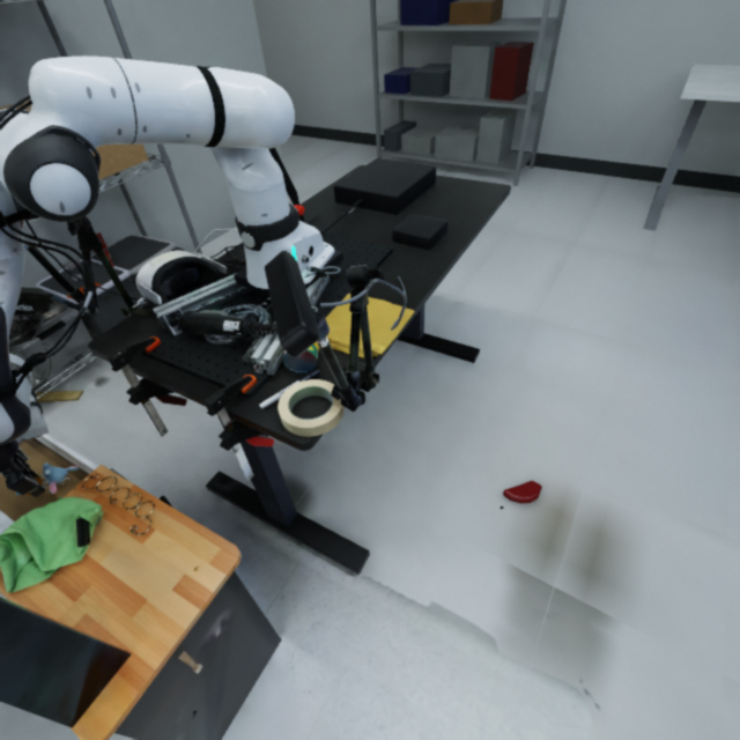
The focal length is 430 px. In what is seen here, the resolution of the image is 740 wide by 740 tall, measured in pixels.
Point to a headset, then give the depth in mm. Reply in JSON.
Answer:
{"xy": [156, 286], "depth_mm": 956}

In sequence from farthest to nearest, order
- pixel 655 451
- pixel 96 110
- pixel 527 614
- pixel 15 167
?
pixel 655 451 > pixel 527 614 > pixel 96 110 > pixel 15 167

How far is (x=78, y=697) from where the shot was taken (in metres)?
0.575

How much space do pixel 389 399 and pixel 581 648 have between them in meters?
0.998

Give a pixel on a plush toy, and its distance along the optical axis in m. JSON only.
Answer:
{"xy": [57, 476], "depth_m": 0.932}

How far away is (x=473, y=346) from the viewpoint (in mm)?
1960

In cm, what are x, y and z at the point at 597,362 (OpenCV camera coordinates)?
(97.5, -3.2, 183.8)

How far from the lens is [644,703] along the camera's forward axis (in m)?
1.012

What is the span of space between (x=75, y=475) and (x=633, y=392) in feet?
6.147

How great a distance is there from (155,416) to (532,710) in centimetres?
112.1

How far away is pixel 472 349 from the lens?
1.874 metres

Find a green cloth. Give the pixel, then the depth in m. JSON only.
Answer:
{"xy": [68, 534], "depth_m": 0.768}

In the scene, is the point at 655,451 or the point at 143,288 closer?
the point at 143,288

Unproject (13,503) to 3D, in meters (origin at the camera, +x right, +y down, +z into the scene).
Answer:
(-0.795, 0.297, 0.953)

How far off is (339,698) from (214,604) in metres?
0.498

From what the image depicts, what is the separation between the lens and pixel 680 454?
4.883 ft

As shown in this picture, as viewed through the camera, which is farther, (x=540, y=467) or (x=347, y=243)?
(x=540, y=467)

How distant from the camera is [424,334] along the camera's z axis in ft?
6.455

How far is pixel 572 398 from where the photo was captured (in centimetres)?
170.1

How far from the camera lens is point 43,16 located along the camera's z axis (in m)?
1.727
